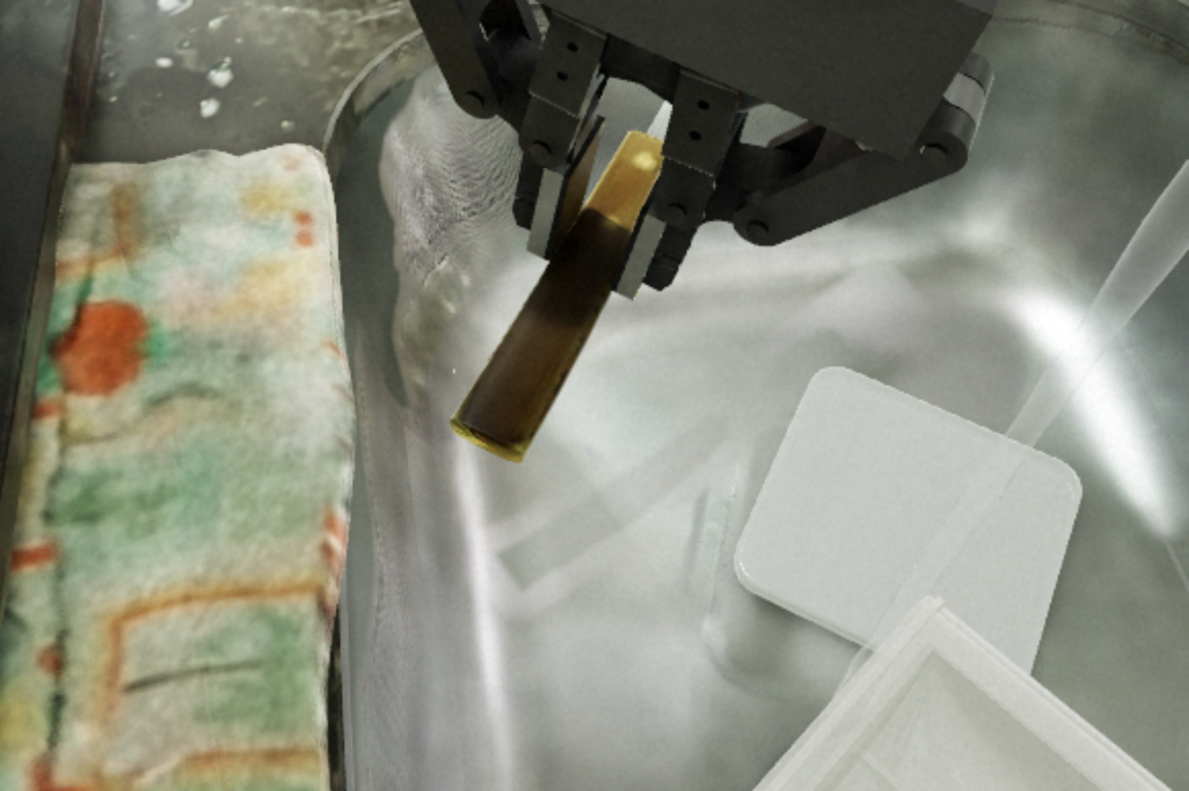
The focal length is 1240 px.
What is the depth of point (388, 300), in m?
0.472
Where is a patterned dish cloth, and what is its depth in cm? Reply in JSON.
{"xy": [179, 728], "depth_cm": 26.9}
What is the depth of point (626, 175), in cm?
33.5
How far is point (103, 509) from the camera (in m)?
0.304
